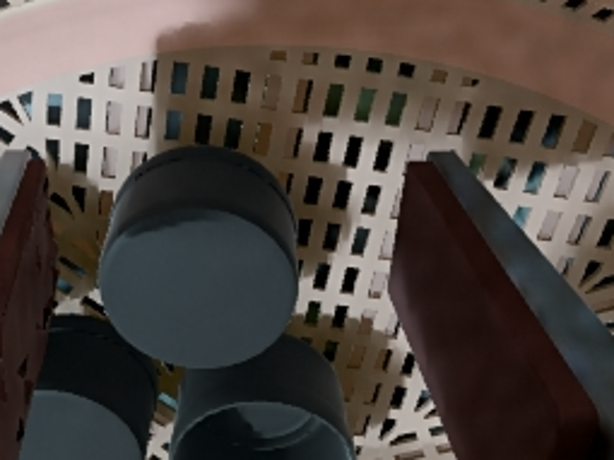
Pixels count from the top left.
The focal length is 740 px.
[request] Less than 27 cm from the camera: is that where the black cap at pixel x=191, y=225 is?
[reply] yes
[request] What distance separates pixel x=458, y=181 from the camera?
[reply] 9.3 cm
[request] Pixel x=275, y=413 and pixel x=350, y=97: which is further from the camera?
[reply] pixel x=275, y=413
